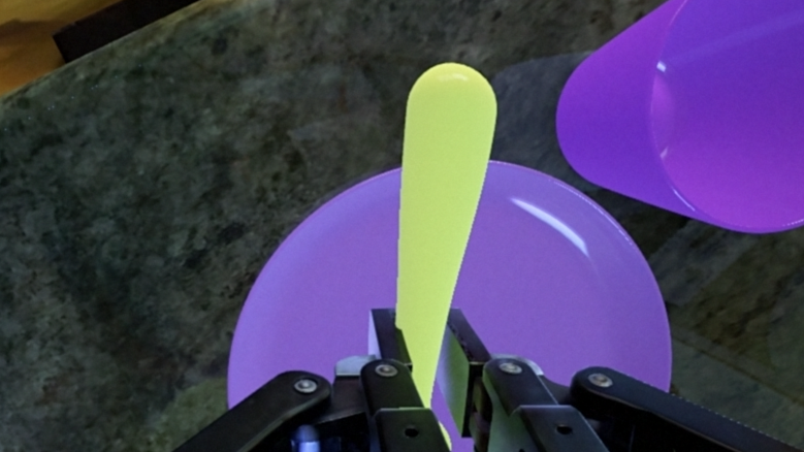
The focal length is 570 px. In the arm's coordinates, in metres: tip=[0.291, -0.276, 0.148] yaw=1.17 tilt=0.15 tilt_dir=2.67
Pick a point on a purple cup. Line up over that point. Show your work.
Purple cup: pixel (772, 45)
Where the gripper would land: (381, 288)
Error right in the picture ~ 0.124 m
Error up in the picture ~ 0.090 m
Picture right, in the arm's axes = (cos(yaw), sin(yaw)) = (cos(1.17), sin(1.17)) = (0.390, 0.921)
Picture up, in the arm's axes = (-sin(yaw), cos(yaw)) = (-0.921, 0.390)
Move = error right * picture right + error up * picture up = 0.124 * (0.390, 0.921) + 0.090 * (-0.921, 0.390) = (-0.035, 0.149) m
Target = tip + move = (0.291, -0.276) + (-0.035, 0.149) = (0.256, -0.127) m
Length of the move = sqrt((-0.035)**2 + 0.149**2) = 0.153 m
Lined up to begin with (within 0.02 m)? 0.153 >= 0.02, so no
